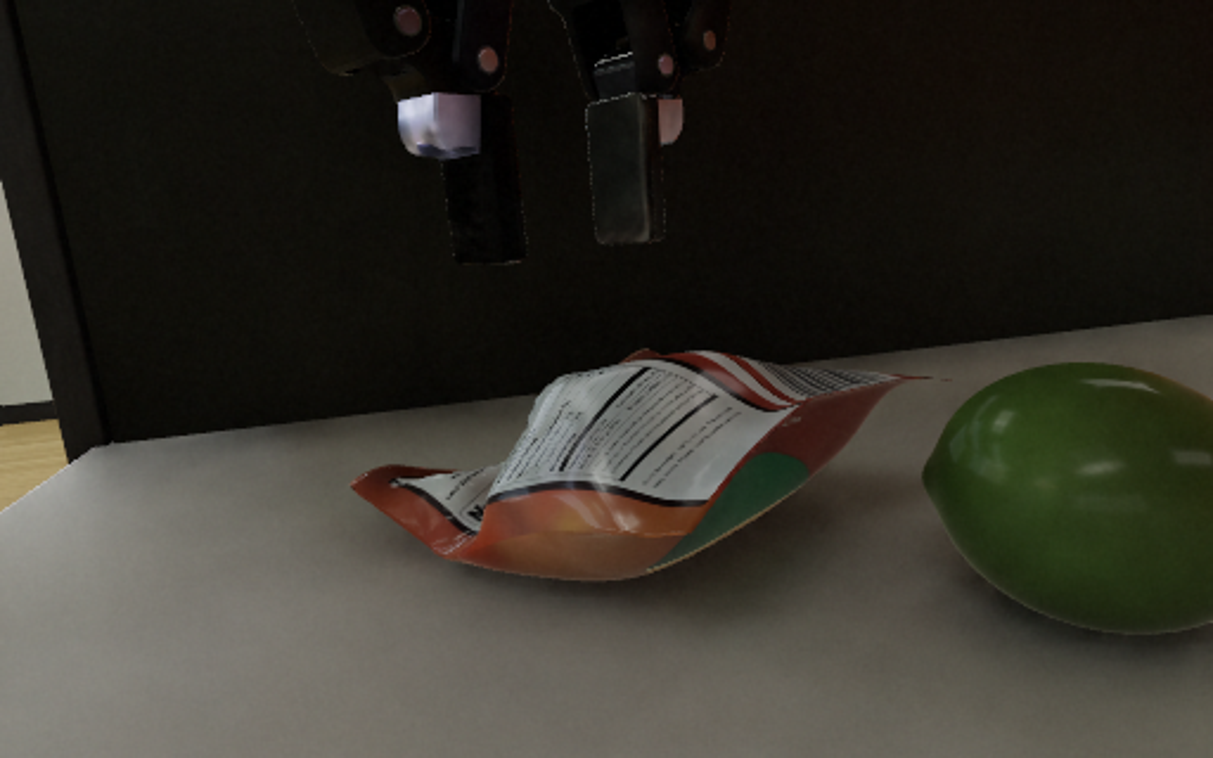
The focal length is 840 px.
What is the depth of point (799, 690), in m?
0.167
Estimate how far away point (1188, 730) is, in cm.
14.7
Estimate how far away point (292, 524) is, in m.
0.275
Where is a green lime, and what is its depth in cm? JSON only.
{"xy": [1062, 491], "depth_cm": 15.9}
